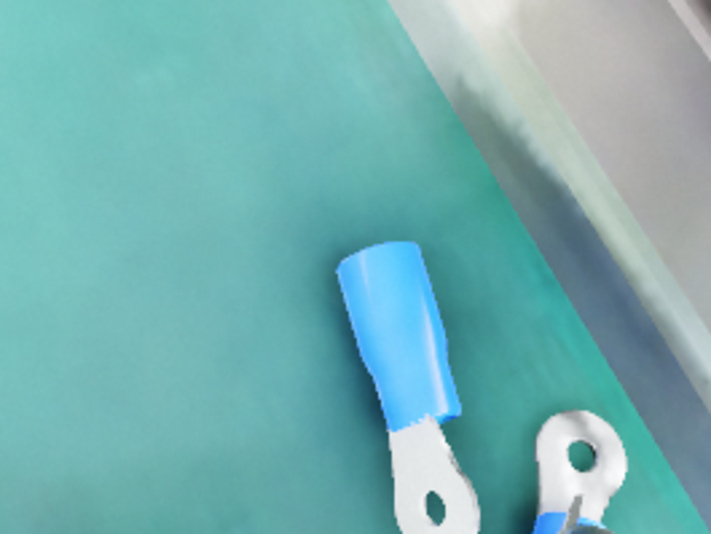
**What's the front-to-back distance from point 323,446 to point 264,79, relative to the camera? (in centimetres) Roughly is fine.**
2 centimeters

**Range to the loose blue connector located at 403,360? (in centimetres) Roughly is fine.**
12 centimeters

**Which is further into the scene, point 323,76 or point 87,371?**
Point 323,76

